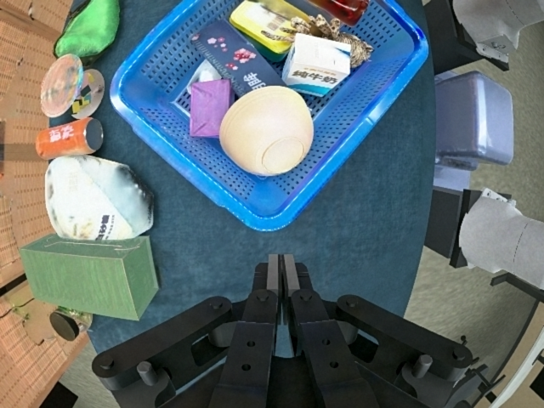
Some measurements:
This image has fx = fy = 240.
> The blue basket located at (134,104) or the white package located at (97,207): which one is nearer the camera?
That would be the blue basket.
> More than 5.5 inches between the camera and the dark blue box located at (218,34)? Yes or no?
yes
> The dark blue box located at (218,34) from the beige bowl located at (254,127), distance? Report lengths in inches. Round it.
Somewhere around 6 inches.
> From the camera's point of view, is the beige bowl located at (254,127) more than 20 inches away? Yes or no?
no
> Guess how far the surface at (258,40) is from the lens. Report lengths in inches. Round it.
Looks like 10 inches.
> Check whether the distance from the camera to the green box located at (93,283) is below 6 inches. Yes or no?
no
